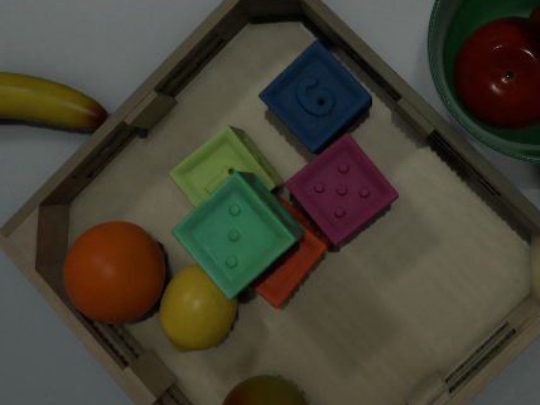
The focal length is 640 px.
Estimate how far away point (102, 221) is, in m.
0.491
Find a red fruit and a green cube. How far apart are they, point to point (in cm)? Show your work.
Red fruit: at (488, 75), depth ≈ 39.4 cm
Green cube: at (234, 240), depth ≈ 37.0 cm
Gap in the image plane ≈ 18.4 cm
Depth gap = 39.4 - 37.0 = 2.4 cm
Distance = √(gap in the image plane² + depth gap²) = √(18.4² + 2.4²) = 18.6 cm
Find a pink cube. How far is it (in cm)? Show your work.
Pixel: (355, 187)
Edges: (315, 157), (367, 221)
Apparent size = √((367 - 315)² + (221 - 157)²) = 82 px
Physical size ≈ 5.4 cm
Depth = focal length · physical size / apparent size = 640 · 5.4 / 82 = 42.1 cm
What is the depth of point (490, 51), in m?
0.391
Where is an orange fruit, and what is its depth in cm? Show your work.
Pixel: (100, 268)
Edges: (78, 309), (151, 235)
Apparent size = √((151 - 78)² + (309 - 235)²) = 104 px
Physical size ≈ 6.8 cm
Depth = focal length · physical size / apparent size = 640 · 6.8 / 104 = 41.8 cm
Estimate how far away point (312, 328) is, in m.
0.465
